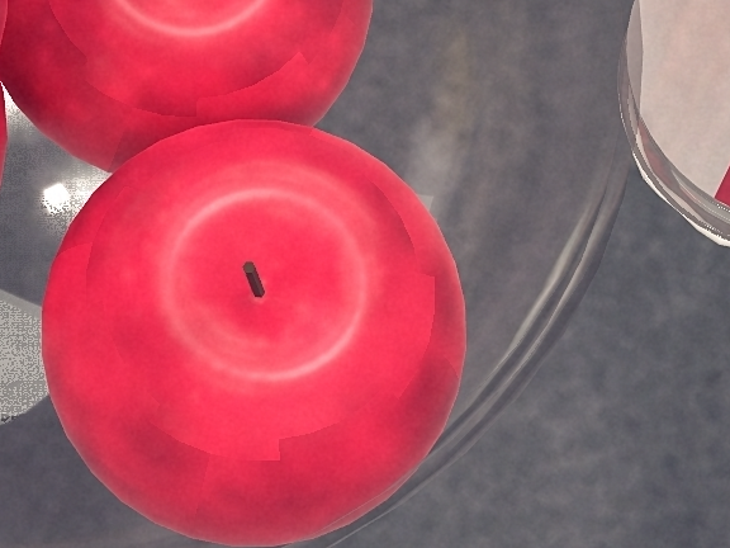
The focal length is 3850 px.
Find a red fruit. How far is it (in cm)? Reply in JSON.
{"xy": [264, 288], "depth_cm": 59.7}
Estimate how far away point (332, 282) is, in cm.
59.3
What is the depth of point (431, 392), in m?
0.60
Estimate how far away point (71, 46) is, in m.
0.63
